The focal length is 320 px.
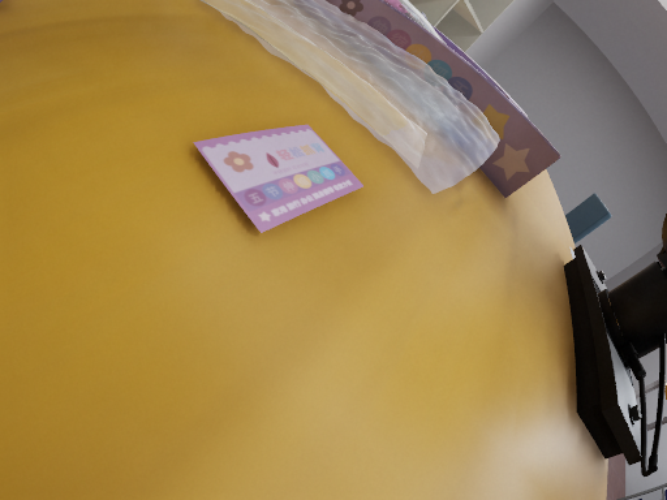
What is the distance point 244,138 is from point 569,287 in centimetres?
29.1

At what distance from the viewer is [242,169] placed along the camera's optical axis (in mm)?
87

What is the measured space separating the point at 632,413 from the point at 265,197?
0.757 feet

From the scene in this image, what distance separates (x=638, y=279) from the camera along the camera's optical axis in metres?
0.17

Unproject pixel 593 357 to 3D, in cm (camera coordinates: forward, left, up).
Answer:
(15.6, -17.0, -7.0)

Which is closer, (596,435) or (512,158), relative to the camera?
(596,435)

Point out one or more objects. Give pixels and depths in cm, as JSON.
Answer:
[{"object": "card", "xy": [308, 166], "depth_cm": 10.6}, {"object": "purple storage box", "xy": [519, 137], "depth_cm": 21.6}, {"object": "clear plastic bag", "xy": [344, 78], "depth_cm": 15.2}]

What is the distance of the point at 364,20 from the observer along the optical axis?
23.3cm

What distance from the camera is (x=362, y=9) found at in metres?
0.23

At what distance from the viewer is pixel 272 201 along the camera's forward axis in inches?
3.44

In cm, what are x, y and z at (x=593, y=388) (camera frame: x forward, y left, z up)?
(13.7, -15.5, -8.3)

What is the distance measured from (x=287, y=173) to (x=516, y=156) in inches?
8.37

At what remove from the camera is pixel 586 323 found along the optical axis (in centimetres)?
18.6

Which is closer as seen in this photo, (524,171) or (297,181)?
(297,181)

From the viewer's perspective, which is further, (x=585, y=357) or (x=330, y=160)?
(x=585, y=357)

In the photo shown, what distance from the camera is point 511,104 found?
0.675ft

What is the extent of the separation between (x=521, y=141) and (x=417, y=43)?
0.12 metres

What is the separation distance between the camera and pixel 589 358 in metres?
0.16
